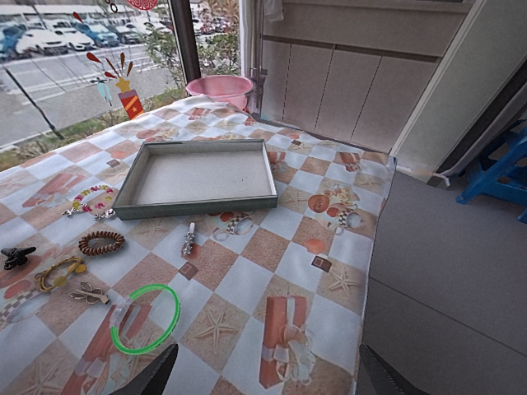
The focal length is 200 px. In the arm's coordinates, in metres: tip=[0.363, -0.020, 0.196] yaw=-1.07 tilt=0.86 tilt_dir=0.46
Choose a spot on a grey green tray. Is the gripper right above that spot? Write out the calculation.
Grey green tray: at (226, 178)
Where the gripper would land: (259, 365)
Gap right in the picture: about -0.082 m
Gap up in the picture: about 0.332 m
Picture right, in the arm's axes = (cos(yaw), sin(yaw)) = (cos(-1.07), sin(-1.07)) = (0.480, -0.877)
Picture up, in the arm's axes = (-sin(yaw), cos(yaw)) = (0.877, 0.480)
Move = gap right * picture right + gap up * picture up = -0.082 * (0.480, -0.877) + 0.332 * (0.877, 0.480) = (0.252, 0.231) m
New position = tip + move = (0.363, -0.020) + (0.252, 0.231) = (0.615, 0.211) m
Distance to move = sqrt(0.252^2 + 0.231^2) = 0.342 m
Lined up (within 0.02 m)? 0.342 >= 0.02, so no
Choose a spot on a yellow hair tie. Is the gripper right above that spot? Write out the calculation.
Yellow hair tie: at (58, 283)
Where the gripper would land: (259, 365)
Gap right in the picture: about -0.281 m
Gap up in the picture: about 0.085 m
Picture right, in the arm's axes = (cos(yaw), sin(yaw)) = (cos(-1.07), sin(-1.07)) = (0.480, -0.877)
Picture up, in the arm's axes = (-sin(yaw), cos(yaw)) = (0.877, 0.480)
Move = gap right * picture right + gap up * picture up = -0.281 * (0.480, -0.877) + 0.085 * (0.877, 0.480) = (-0.060, 0.287) m
New position = tip + move = (0.363, -0.020) + (-0.060, 0.287) = (0.303, 0.267) m
Distance to move = sqrt((-0.060)^2 + 0.287^2) = 0.293 m
Lined up (within 0.02 m)? 0.293 >= 0.02, so no
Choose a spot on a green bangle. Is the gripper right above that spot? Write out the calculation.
Green bangle: at (114, 327)
Where the gripper would land: (259, 365)
Gap right in the picture: about -0.179 m
Gap up in the picture: about 0.034 m
Picture right, in the arm's axes = (cos(yaw), sin(yaw)) = (cos(-1.07), sin(-1.07)) = (0.480, -0.877)
Picture up, in the arm's axes = (-sin(yaw), cos(yaw)) = (0.877, 0.480)
Move = gap right * picture right + gap up * picture up = -0.179 * (0.480, -0.877) + 0.034 * (0.877, 0.480) = (-0.056, 0.173) m
New position = tip + move = (0.363, -0.020) + (-0.056, 0.173) = (0.307, 0.153) m
Distance to move = sqrt((-0.056)^2 + 0.173^2) = 0.182 m
Lined up (within 0.02 m)? 0.182 >= 0.02, so no
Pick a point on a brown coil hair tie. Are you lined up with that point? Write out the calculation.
Brown coil hair tie: at (118, 239)
Where the gripper would land: (259, 365)
Gap right in the picture: about -0.233 m
Gap up in the picture: about 0.157 m
Picture right, in the arm's axes = (cos(yaw), sin(yaw)) = (cos(-1.07), sin(-1.07)) = (0.480, -0.877)
Picture up, in the arm's axes = (-sin(yaw), cos(yaw)) = (0.877, 0.480)
Move = gap right * picture right + gap up * picture up = -0.233 * (0.480, -0.877) + 0.157 * (0.877, 0.480) = (0.026, 0.280) m
New position = tip + move = (0.363, -0.020) + (0.026, 0.280) = (0.389, 0.260) m
Distance to move = sqrt(0.026^2 + 0.280^2) = 0.281 m
Lined up (within 0.02 m)? 0.281 >= 0.02, so no
